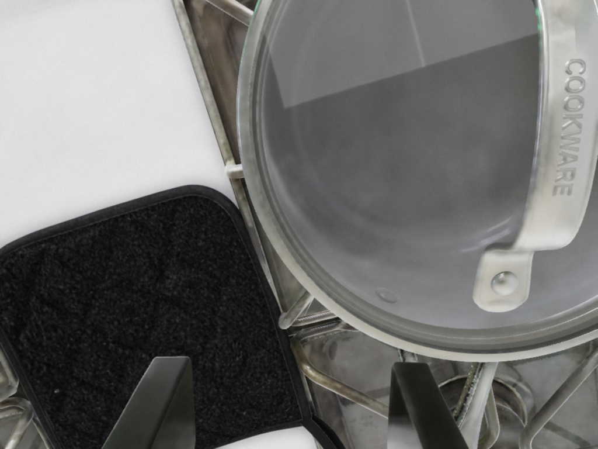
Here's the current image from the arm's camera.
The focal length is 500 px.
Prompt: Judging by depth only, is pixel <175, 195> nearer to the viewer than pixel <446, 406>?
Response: no

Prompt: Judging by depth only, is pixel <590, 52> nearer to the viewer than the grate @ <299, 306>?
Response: yes

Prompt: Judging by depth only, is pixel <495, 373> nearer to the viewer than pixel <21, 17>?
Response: no

